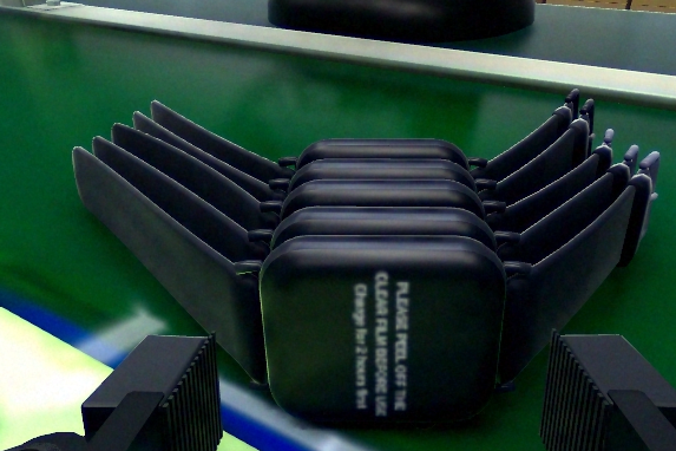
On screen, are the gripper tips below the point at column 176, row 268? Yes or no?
Yes.
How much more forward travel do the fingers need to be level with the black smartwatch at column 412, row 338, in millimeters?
About 15 millimeters.
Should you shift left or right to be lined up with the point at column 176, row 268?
Left.
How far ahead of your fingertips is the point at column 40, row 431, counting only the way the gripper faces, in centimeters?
About 1.6 centimeters.
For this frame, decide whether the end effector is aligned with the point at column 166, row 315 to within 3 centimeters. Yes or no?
No.
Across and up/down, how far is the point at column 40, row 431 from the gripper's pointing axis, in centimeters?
6.2 centimeters to the left, 2.0 centimeters down.
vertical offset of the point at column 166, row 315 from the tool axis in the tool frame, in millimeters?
15 millimeters down.
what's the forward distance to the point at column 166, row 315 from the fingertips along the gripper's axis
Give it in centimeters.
About 5.3 centimeters.
